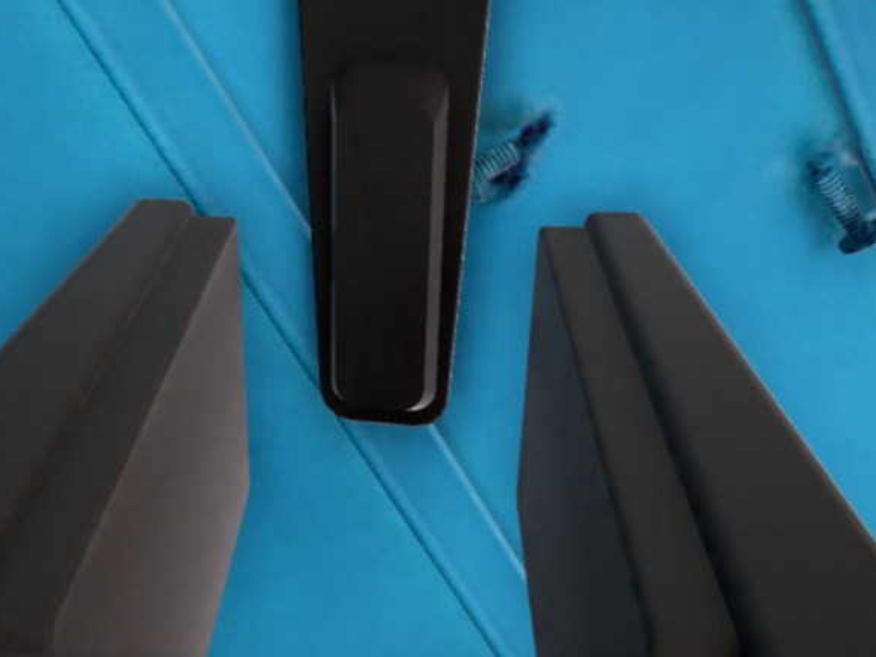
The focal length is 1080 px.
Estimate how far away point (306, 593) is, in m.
0.10
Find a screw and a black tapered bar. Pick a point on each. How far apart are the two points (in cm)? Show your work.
Screw: pixel (860, 222), depth ≈ 8.4 cm
Black tapered bar: pixel (402, 130), depth ≈ 7.7 cm
Gap in the image plane ≈ 3.6 cm
Depth gap = 8.4 − 7.7 = 0.7 cm
Distance = √(gap in the image plane² + depth gap²) = √(3.6² + 0.7²) = 3.7 cm
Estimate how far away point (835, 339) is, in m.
0.09
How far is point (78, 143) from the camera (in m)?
0.09
